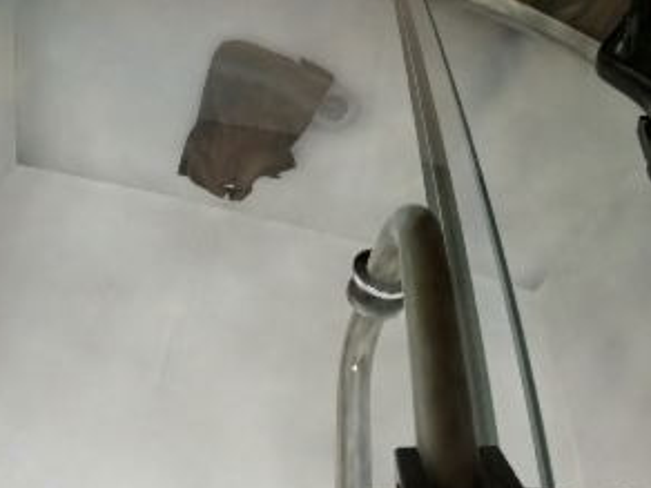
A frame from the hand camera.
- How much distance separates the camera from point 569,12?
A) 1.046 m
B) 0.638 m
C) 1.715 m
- A
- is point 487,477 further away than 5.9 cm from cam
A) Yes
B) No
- A
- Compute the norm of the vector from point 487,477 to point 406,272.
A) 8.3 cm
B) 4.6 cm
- A
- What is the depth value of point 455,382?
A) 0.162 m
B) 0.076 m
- A
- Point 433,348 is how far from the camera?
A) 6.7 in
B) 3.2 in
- A
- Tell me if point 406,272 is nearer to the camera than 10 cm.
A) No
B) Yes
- A
